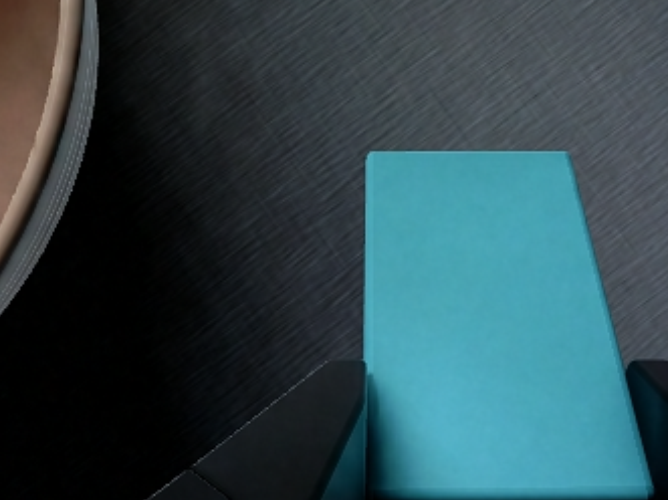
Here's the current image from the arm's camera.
(1) Point x=293, y=113 — depth? Use cm. Digits only.
Solution: 21.0
(2) I want to know how far point x=497, y=472 is from the camera. Use cm. Digits only.
Solution: 10.0
(3) In this picture, how far from the camera is point x=344, y=73? Use cm. Digits only.
Solution: 21.0
(4) Does point x=15, y=446 lie farther from the camera than point x=656, y=390? Answer yes or no.
Solution: yes
(5) Give me the depth of point x=160, y=144. Use cm. Digits only.
Solution: 21.0
